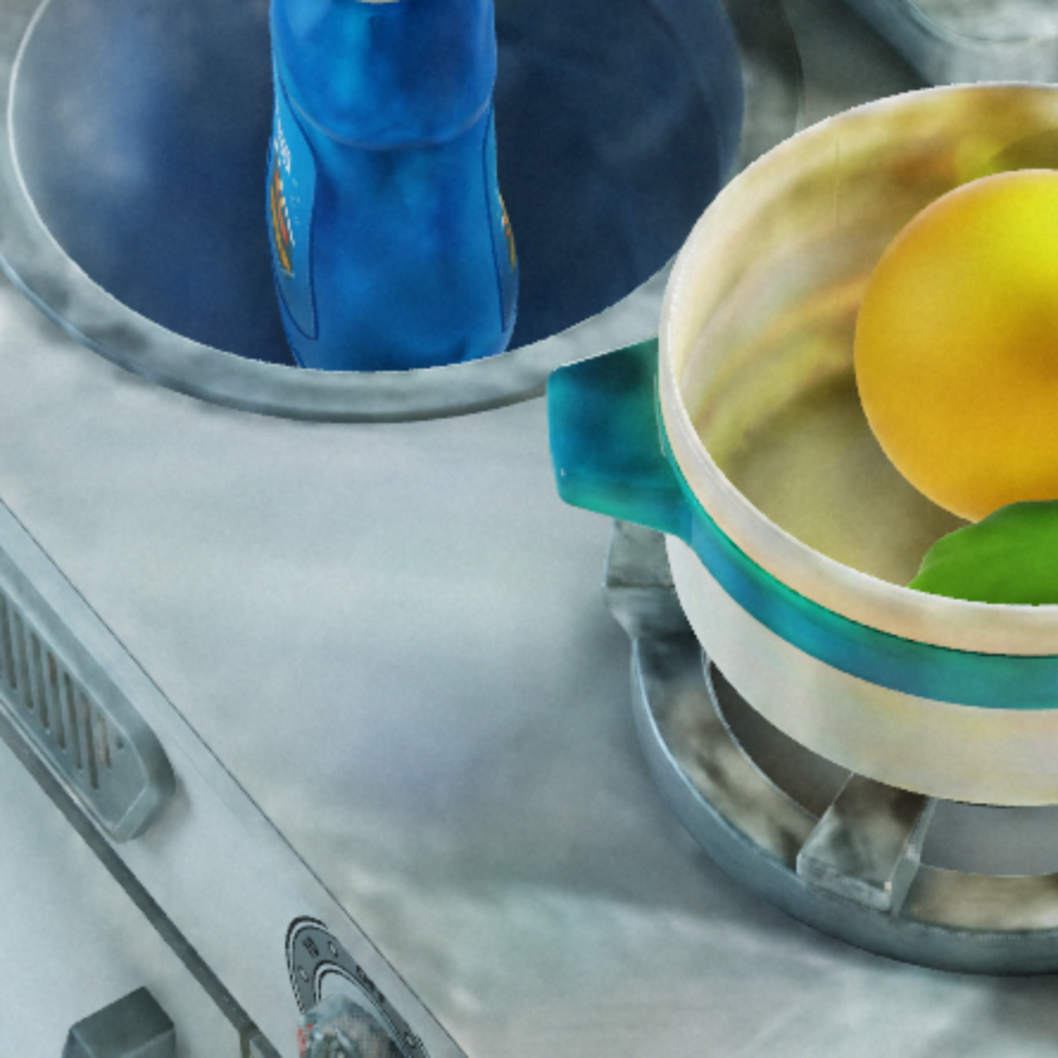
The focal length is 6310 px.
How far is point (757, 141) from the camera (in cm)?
121.5
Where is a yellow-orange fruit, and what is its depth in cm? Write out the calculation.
Pixel: (1014, 276)
Endpoints: (1016, 171), (1054, 498)
Apparent size = sqrt((1054 - 1016)^2 + (498 - 171)^2) = 329 px
True size ≈ 5.7 cm
Depth = focal length * true size / apparent size = 6310 * 5.7 / 329 = 109.3 cm
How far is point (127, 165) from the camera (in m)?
1.276
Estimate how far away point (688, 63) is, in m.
1.260
